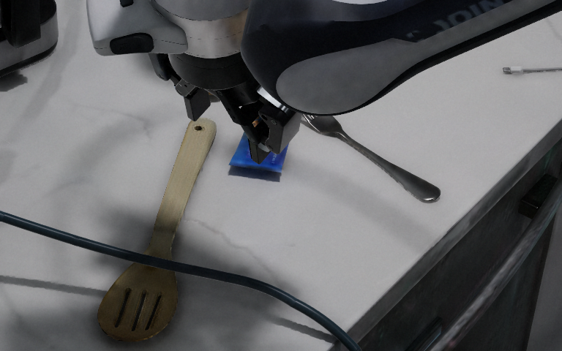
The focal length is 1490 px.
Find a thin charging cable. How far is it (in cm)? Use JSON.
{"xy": [519, 70], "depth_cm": 150.0}
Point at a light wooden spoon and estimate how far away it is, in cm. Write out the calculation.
Pixel: (167, 282)
Opposite edges: (104, 296), (174, 312)
Size in pixels = √((174 − 104)² + (312 − 296)²) = 72 px
Actual size ≈ 6.1 cm
Distance = focal length × actual size ÷ size in pixels = 1490 × 6.1 ÷ 72 = 126.2 cm
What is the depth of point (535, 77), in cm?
150.1
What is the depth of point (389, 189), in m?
1.360
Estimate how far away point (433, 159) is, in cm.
139.6
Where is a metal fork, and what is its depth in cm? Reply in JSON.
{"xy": [328, 123], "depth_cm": 142.5}
